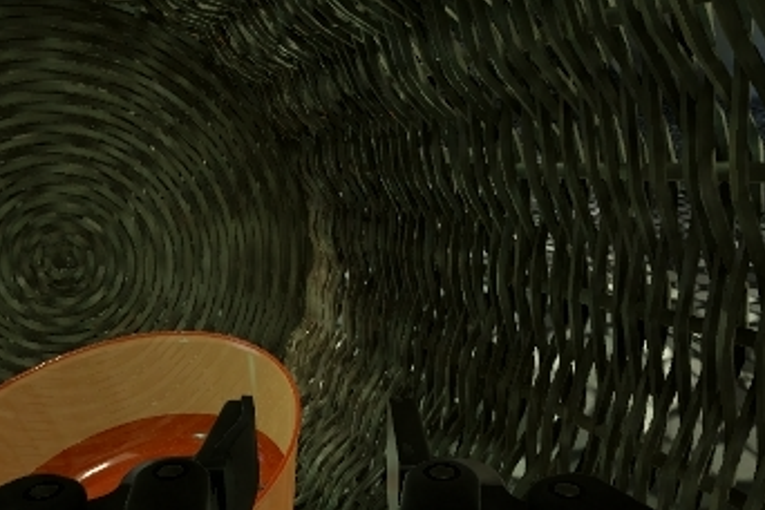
Question: Horizontal alignment with the wicker trash can at x=30, y=200 requires moving which way, left or right?
[A] right
[B] left
Answer: B

Question: Horizontal alignment with pixel x=484, y=457 requires moving which way, left or right?
[A] left
[B] right
Answer: B

Question: I need the approach-axis distance from the fingertips to the wicker trash can at x=30, y=200.
[A] 13.2cm
[B] 9.3cm
Answer: B

Question: What is the projected distance from the fingertips to pixel x=484, y=457 along the approach direction?
[A] 4.3cm
[B] 3.0cm
Answer: B

